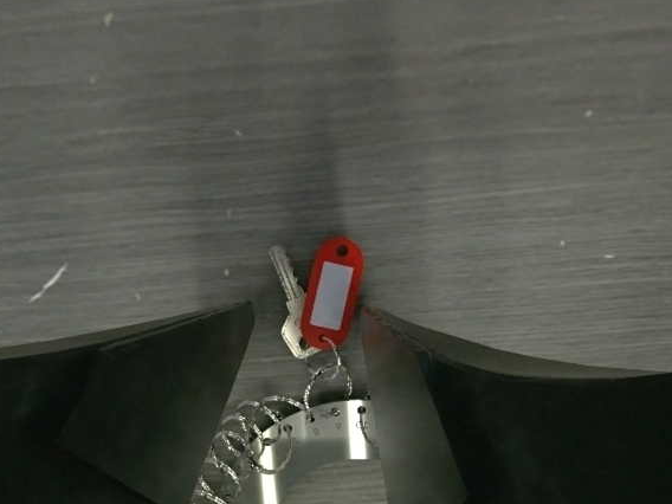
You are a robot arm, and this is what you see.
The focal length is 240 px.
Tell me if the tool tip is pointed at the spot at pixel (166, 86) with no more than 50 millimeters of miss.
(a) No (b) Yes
a
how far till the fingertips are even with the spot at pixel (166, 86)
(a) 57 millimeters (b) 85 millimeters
a
